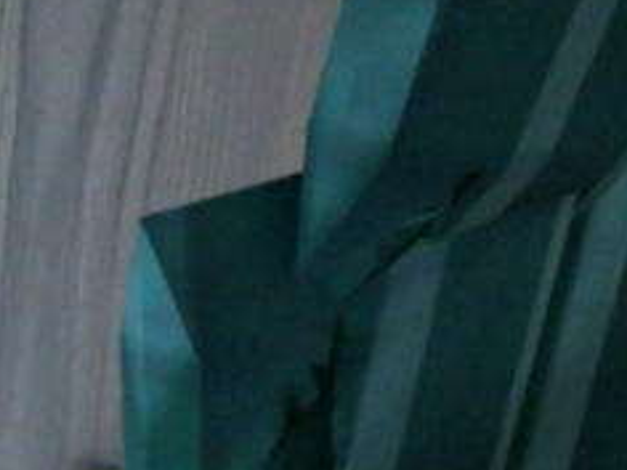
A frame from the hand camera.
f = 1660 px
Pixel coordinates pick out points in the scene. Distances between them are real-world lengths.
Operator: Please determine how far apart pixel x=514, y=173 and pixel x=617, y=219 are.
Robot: 31 millimeters.
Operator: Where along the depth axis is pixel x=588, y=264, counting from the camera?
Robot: 117 millimeters.
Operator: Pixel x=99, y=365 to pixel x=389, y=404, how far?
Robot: 418 millimeters.
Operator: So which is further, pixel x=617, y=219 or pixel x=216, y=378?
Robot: Pixel x=617, y=219.
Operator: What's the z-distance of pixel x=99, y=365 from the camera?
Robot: 499 millimeters.
